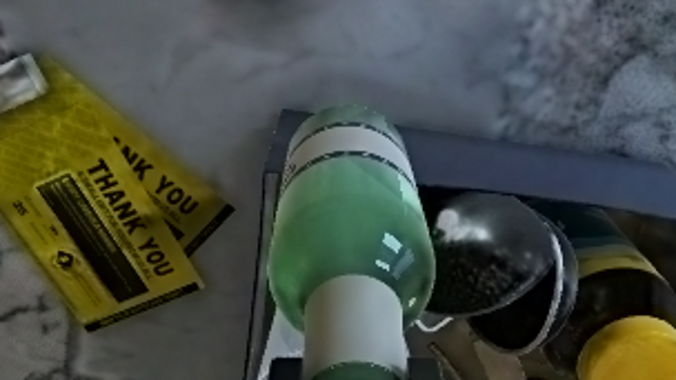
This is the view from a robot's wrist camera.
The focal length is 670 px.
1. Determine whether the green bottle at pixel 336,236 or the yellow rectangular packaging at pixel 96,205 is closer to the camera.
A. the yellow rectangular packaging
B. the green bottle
B
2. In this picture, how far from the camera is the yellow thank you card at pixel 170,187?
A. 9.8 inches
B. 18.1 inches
B
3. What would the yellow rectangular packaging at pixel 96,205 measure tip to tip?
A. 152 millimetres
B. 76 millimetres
A
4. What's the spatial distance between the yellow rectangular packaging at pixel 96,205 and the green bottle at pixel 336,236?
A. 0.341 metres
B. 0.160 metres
A
